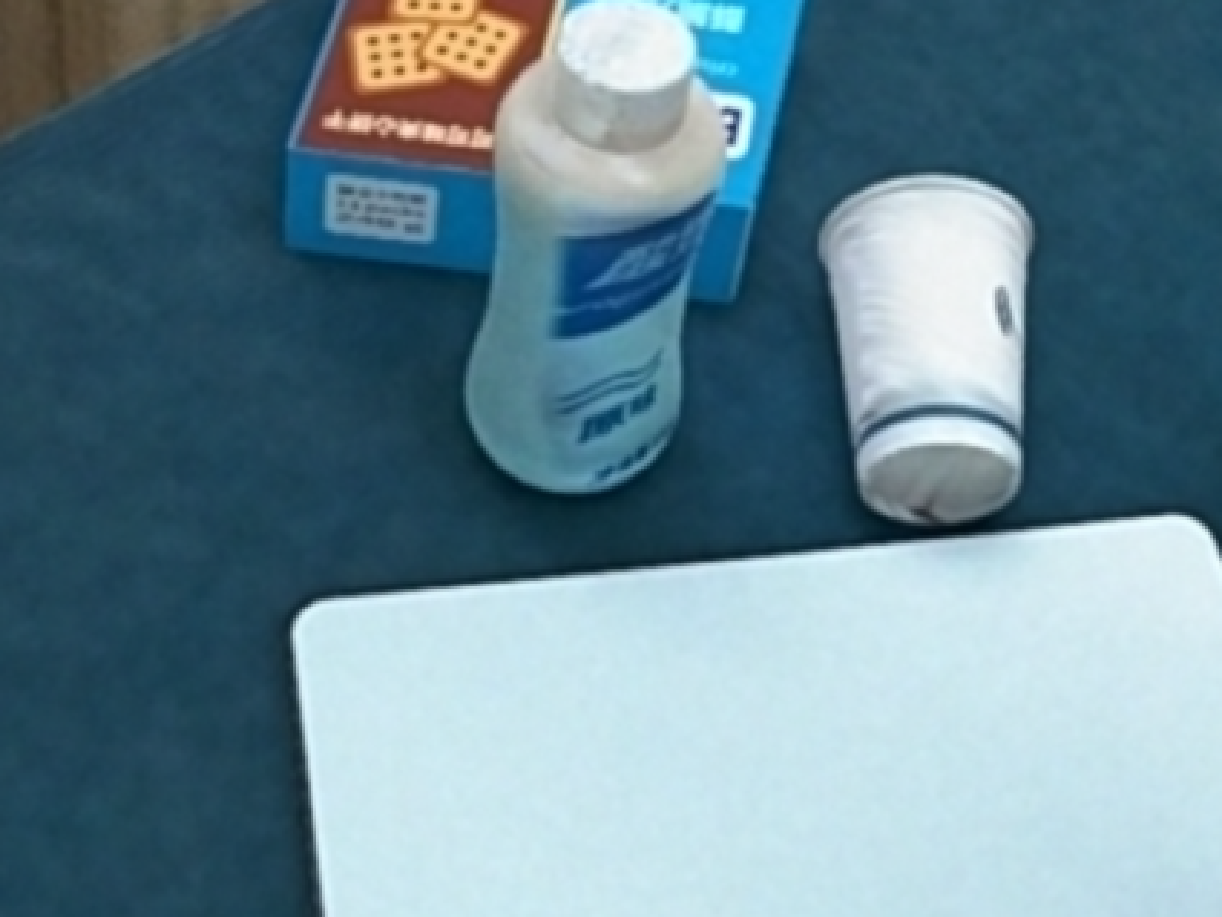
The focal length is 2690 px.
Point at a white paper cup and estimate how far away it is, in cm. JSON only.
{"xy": [912, 357], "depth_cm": 85.5}
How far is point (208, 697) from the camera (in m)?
0.784
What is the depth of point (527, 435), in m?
0.833
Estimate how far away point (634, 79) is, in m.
0.748
